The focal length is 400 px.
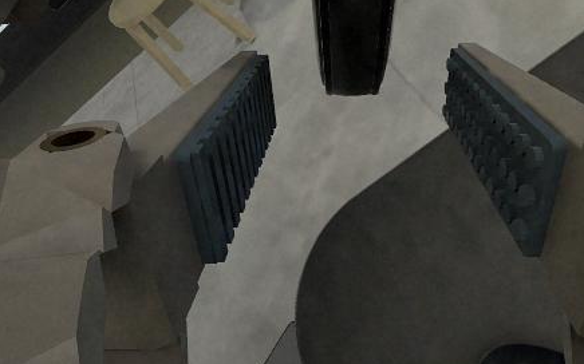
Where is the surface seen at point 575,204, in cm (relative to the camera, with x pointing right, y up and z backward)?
(3.5, -0.3, -4.5)

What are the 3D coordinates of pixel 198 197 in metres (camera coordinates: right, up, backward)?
(-0.012, -0.002, -0.056)

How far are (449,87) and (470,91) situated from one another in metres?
0.017

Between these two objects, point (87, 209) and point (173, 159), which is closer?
point (87, 209)

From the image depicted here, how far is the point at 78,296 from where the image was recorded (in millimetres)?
24

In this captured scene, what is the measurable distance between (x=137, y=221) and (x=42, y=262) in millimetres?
16

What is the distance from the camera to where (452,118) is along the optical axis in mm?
89

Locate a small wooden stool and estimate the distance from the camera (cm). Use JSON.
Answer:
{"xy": [123, 11], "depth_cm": 119.7}

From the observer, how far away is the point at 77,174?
38 mm

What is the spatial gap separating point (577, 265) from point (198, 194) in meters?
0.049

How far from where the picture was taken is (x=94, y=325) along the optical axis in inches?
0.99

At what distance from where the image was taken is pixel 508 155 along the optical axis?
60 millimetres

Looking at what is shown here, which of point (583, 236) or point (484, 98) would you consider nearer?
point (583, 236)

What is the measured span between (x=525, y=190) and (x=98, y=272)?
0.167ft

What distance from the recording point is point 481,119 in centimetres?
7.2

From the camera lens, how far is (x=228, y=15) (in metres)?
1.227

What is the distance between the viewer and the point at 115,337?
2.08 inches
